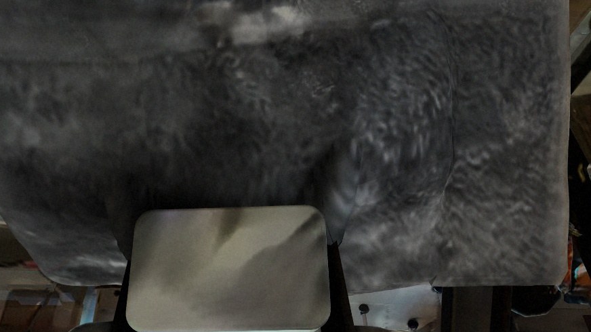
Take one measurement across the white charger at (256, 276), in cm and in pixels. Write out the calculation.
Physical size ≈ 3.7 cm
Edges: (129, 280), (328, 274)
Apparent size = sqrt((328 - 129)^2 + (280 - 274)^2) = 199 px
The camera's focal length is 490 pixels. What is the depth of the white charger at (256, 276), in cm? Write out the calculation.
Distance from the camera = focal length * physical size / apparent size = 490 * 3.7 / 199 = 9.1 cm
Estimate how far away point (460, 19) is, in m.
0.14
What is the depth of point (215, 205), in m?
0.12
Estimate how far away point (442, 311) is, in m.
0.32
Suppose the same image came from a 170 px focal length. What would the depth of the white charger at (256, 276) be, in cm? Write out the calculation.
Distance from the camera = focal length * physical size / apparent size = 170 * 3.7 / 199 = 3.2 cm
